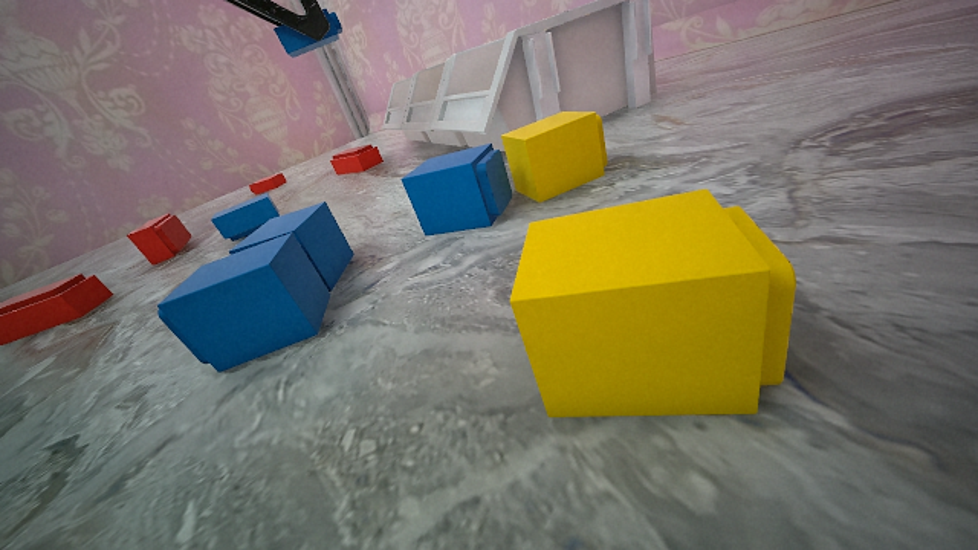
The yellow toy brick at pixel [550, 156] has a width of 5.0 centimetres.
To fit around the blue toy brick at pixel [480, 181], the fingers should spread 5.1 centimetres.
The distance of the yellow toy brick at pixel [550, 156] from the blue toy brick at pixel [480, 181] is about 3.8 centimetres.
